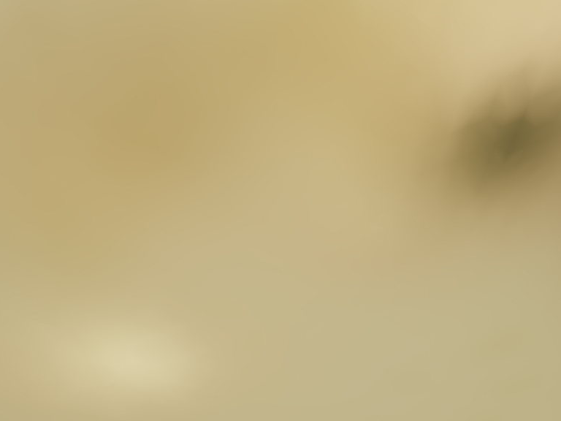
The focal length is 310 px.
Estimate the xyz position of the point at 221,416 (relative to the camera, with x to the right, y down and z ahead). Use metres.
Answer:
(-0.121, 0.431, 0.658)

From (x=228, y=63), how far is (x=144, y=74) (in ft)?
0.267

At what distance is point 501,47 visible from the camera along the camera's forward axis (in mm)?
277

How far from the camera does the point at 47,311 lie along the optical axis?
492mm

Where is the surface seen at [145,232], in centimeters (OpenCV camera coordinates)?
(-16.9, 2.8, 40.6)

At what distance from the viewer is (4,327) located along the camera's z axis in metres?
0.514

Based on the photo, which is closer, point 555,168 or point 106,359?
point 555,168

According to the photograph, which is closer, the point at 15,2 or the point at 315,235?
the point at 15,2

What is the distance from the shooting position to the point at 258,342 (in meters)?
0.521

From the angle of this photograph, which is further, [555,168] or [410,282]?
[410,282]

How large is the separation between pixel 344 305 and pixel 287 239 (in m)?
0.152

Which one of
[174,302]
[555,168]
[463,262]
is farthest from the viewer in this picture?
[174,302]

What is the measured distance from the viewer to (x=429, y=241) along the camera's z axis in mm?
399

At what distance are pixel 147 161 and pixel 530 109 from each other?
410 millimetres

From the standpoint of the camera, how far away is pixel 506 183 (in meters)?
0.350

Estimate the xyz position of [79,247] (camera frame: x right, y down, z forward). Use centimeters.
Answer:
(-26.0, 4.8, 42.3)

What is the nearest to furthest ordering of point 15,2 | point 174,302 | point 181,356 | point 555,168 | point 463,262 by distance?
point 15,2 < point 555,168 < point 463,262 < point 174,302 < point 181,356

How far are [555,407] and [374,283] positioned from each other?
0.572m

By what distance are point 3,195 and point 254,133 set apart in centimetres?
30.5

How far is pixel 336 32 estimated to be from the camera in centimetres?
27.8

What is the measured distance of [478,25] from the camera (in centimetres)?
26.8

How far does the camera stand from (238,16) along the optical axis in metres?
0.276

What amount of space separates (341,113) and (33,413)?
82.6 centimetres
